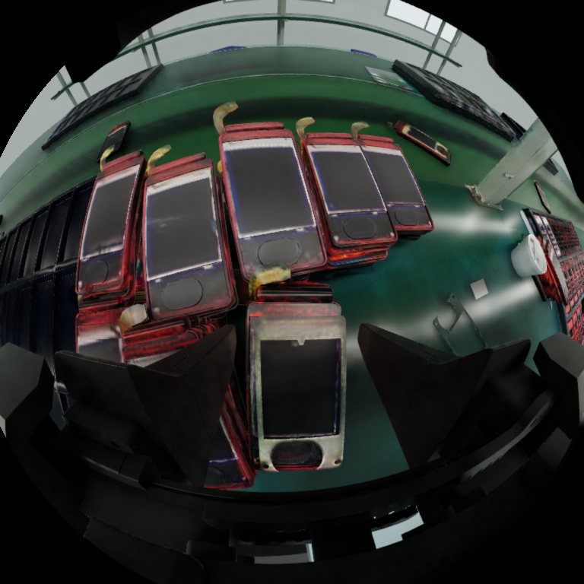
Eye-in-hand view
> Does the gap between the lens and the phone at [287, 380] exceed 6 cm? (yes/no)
yes
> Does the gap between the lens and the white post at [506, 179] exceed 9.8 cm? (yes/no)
yes
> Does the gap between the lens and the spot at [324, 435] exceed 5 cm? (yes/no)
yes
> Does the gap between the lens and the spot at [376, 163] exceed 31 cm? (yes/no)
no
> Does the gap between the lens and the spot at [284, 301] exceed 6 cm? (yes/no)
yes
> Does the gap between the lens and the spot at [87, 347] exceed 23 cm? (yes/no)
no
